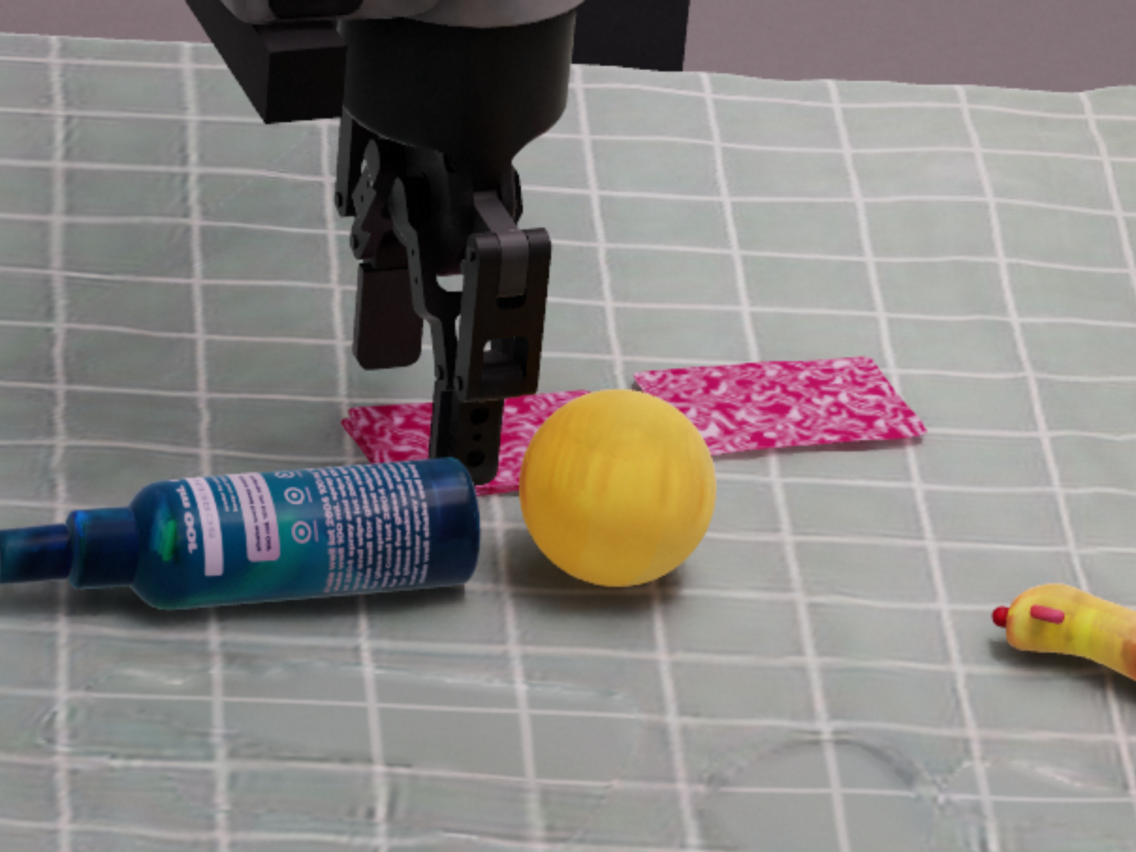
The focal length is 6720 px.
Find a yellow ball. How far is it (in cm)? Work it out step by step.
Position in the image: (621, 512)
Edge pixels: (519, 488), (716, 488)
Apparent span = 716 - 519 = 197 px
True span ≈ 6.3 cm
Depth = focal length × true span / apparent span = 6720 × 6.3 / 197 = 214.9 cm
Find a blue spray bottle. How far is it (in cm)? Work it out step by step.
Position in the image: (356, 535)
Edge pixels: (267, 472), (278, 599)
Apparent span = √((278 - 267)² + (599 - 472)²) = 127 px
True span ≈ 4.0 cm
Depth = focal length × true span / apparent span = 6720 × 4.0 / 127 = 211.7 cm
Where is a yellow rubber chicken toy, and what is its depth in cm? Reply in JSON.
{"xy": [1061, 617], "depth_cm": 212.6}
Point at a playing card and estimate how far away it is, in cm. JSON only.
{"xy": [828, 401], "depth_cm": 227.0}
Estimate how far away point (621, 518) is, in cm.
211.8
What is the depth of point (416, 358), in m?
2.239
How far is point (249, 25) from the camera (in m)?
2.078
